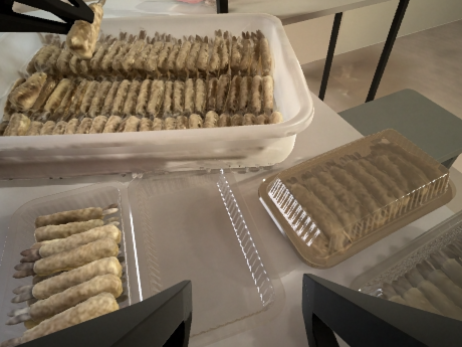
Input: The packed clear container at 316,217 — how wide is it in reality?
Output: 9.9 cm.
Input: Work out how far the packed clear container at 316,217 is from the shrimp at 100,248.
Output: 19.1 cm.
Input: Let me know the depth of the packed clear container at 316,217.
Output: 26.1 cm.
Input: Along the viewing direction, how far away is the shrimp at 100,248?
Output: 26.7 cm.
